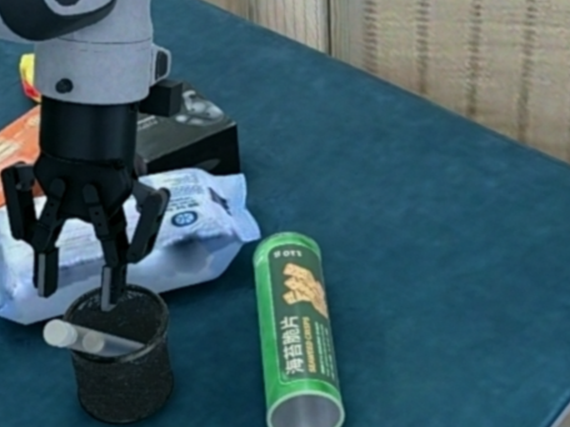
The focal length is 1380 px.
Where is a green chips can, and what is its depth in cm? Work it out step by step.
Location: (288, 335)
Edge pixels: (258, 321), (328, 314)
Size in the image = sqrt((328 - 258)^2 + (321 - 314)^2) = 70 px
Physical size: about 6.2 cm
Distance = focal length * physical size / size in the image = 1380 * 6.2 / 70 = 122.2 cm
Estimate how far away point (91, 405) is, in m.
1.194
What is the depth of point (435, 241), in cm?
136.6
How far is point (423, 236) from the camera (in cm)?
137.2
